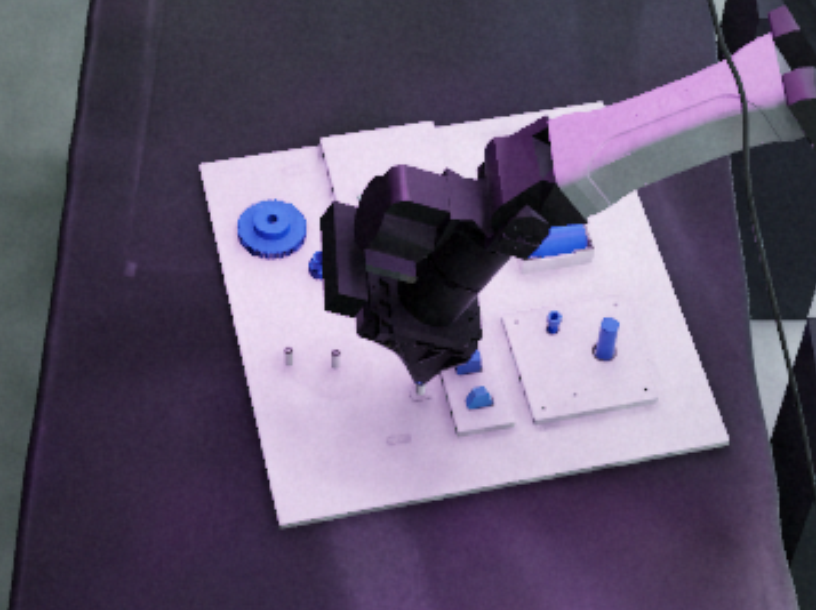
Determine whether the blue disc gear is wider than 0.027 m.
yes
How far does the blue disc gear lie from the point of view of this shot? Reply in plain English.
The blue disc gear appears at a camera distance of 1.91 m.
